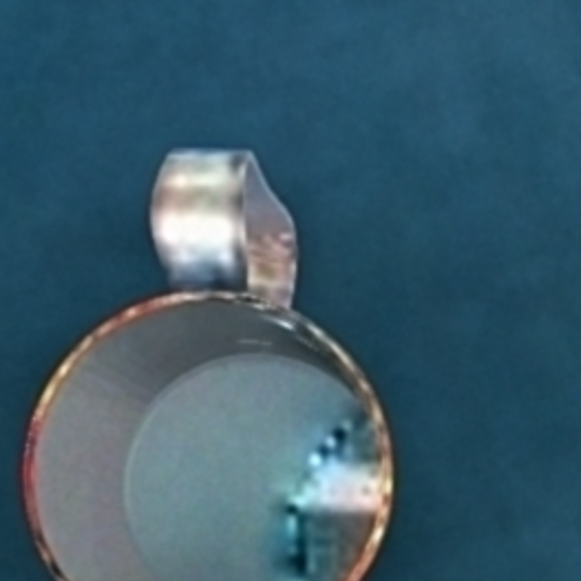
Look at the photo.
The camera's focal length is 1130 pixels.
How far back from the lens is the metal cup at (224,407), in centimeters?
27.5cm.
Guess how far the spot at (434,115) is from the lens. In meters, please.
Somewhere near 0.286m.
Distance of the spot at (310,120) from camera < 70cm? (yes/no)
Yes.
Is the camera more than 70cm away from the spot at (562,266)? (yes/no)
No.
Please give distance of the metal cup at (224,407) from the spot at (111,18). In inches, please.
Approximately 4.0in.
